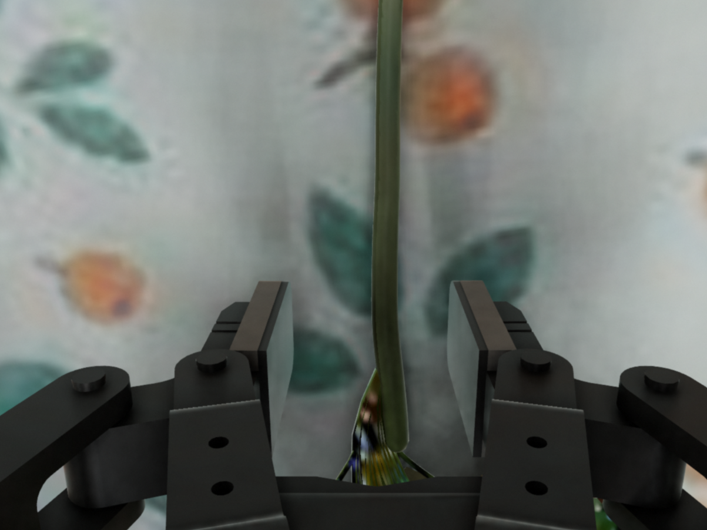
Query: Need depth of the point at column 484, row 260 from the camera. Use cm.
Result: Roughly 17.8 cm from the viewpoint.
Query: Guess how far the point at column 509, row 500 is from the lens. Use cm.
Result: The depth is 7.6 cm.
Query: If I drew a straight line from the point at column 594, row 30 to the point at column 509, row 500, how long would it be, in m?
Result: Best guess: 0.119 m.
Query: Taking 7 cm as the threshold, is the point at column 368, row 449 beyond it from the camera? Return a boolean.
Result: true
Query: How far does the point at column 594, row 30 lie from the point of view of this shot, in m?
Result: It's 0.158 m away.
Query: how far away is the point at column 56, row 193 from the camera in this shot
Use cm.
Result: 17.3 cm, roughly.
